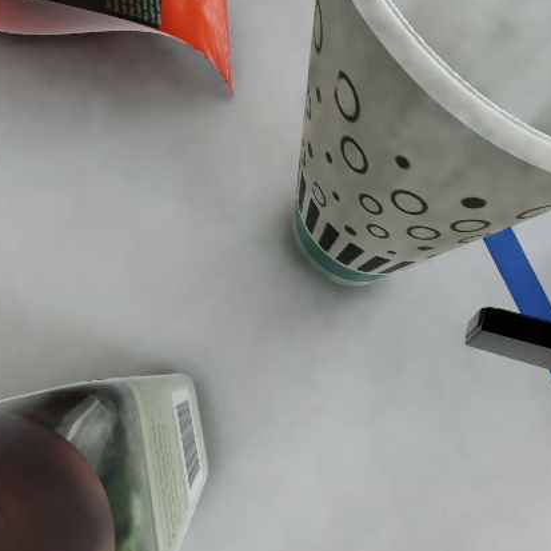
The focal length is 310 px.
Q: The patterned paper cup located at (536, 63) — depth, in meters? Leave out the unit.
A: 0.084
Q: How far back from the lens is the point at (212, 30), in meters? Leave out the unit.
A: 0.158
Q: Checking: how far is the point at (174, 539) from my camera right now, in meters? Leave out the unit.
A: 0.067
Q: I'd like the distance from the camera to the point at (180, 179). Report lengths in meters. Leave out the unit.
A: 0.162
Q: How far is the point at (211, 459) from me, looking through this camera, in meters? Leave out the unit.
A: 0.127
